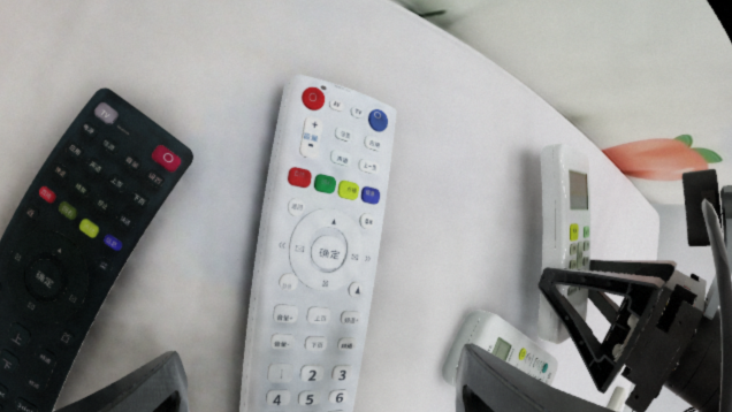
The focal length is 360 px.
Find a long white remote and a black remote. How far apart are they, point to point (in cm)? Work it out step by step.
Long white remote: at (286, 330), depth ≈ 13.2 cm
Black remote: at (14, 384), depth ≈ 8.8 cm
Offset across the image ≈ 10.0 cm
Depth offset = 13.2 - 8.8 = 4.4 cm
Distance = √(offset across the image² + depth offset²) = √(10.0² + 4.4²) = 10.9 cm
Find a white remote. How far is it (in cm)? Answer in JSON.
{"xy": [561, 218], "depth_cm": 18.8}
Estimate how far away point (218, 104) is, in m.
0.132
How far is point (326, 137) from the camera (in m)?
0.133
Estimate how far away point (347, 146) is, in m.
0.137
